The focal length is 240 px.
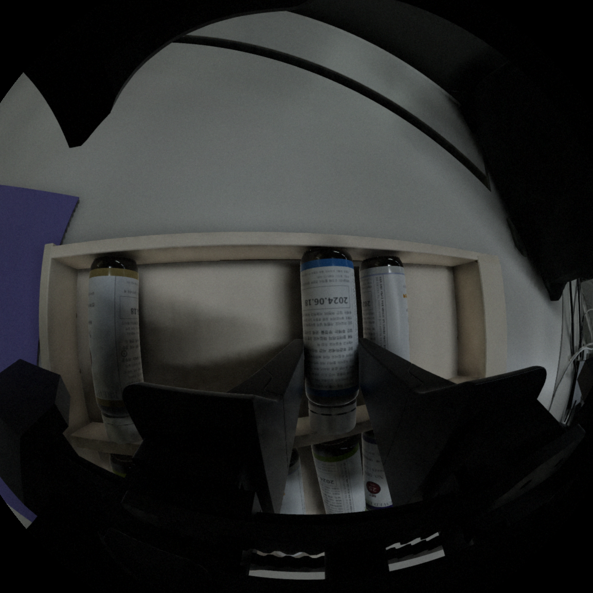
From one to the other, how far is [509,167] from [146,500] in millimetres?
362

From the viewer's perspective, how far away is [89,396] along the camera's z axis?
0.280ft

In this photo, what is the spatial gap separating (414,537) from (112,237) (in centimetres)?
15.5

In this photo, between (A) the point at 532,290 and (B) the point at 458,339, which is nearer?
(B) the point at 458,339

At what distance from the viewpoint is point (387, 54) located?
0.191m

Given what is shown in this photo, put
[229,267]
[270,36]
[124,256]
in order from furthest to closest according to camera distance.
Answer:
[270,36] > [229,267] > [124,256]

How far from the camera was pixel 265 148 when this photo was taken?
12.7 cm

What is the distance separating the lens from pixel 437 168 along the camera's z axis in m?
0.171

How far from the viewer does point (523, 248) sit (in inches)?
8.05

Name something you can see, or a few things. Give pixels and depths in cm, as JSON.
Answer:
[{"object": "white bottle", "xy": [328, 362], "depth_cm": 9.2}]

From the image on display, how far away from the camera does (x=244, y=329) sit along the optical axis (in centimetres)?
11.3

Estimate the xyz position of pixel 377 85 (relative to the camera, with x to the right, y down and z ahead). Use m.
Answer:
(0.081, -0.209, 0.167)

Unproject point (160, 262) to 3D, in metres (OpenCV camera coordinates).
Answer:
(-0.065, -0.016, 0.102)

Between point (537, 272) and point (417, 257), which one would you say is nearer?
point (417, 257)

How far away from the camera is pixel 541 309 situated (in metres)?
0.222

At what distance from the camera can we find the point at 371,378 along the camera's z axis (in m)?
0.085

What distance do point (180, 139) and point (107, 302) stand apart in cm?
10.4

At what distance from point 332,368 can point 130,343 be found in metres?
0.082
